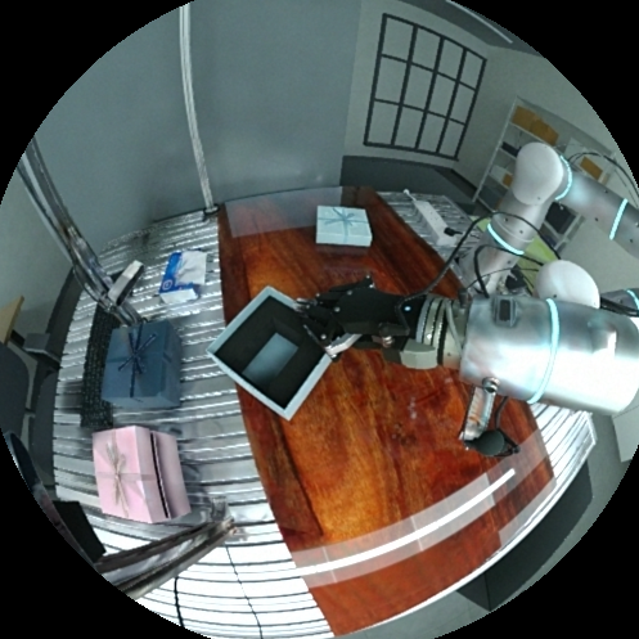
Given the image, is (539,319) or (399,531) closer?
(539,319)

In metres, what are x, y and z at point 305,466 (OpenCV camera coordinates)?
(-0.024, 0.241, 0.335)

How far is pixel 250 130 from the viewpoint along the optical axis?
0.544 m

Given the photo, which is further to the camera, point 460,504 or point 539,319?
point 460,504

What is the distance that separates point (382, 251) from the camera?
621 millimetres

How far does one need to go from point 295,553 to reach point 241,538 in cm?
9.2

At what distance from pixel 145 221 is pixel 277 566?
1055 millimetres

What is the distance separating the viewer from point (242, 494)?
299mm

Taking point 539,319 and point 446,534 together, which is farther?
point 446,534

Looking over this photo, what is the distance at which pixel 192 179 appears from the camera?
61.3 centimetres

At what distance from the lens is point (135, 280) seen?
0.317 metres

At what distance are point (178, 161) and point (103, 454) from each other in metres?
0.802

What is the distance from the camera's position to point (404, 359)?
8.71 inches

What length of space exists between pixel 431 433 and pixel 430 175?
148.1cm

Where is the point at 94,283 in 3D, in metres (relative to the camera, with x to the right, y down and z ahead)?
(-0.390, -0.060, 0.271)

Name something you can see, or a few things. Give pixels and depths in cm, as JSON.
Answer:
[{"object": "dark blue gift box", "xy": [174, 386], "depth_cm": 36.4}, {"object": "light blue box lid", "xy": [328, 229], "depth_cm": 60.7}, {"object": "light blue gift box", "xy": [279, 360], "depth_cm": 38.3}, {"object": "blue tissue pack", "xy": [193, 262], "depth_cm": 49.0}, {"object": "white power strip", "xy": [436, 225], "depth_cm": 67.7}, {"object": "pink gift box", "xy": [118, 473], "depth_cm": 20.9}]

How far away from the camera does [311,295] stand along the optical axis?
20.59 inches

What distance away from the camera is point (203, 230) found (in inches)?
25.77
